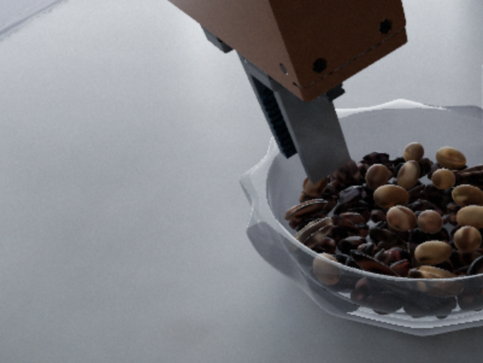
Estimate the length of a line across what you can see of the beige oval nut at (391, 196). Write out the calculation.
Real size ≈ 1.9 cm
Opposite edges: (373, 196), (408, 196)
Apparent size = 408 - 373 = 35 px
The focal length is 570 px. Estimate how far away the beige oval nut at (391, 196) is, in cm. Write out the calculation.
Distance = focal length × real size / apparent size = 570 × 1.9 / 35 = 30.9 cm
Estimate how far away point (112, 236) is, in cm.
36.7
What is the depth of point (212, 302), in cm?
30.9
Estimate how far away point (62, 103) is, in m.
0.558
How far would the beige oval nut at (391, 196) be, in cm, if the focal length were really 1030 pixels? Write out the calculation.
Distance = focal length × real size / apparent size = 1030 × 1.9 / 35 = 55.9 cm
